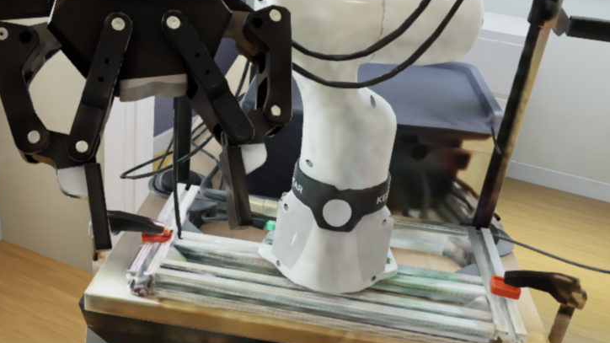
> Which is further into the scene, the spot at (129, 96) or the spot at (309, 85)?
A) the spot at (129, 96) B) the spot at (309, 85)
B) the spot at (309, 85)
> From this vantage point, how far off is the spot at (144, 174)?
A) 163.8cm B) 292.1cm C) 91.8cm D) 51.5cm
C) 91.8cm
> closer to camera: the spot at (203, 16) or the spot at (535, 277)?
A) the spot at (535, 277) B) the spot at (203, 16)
B) the spot at (203, 16)
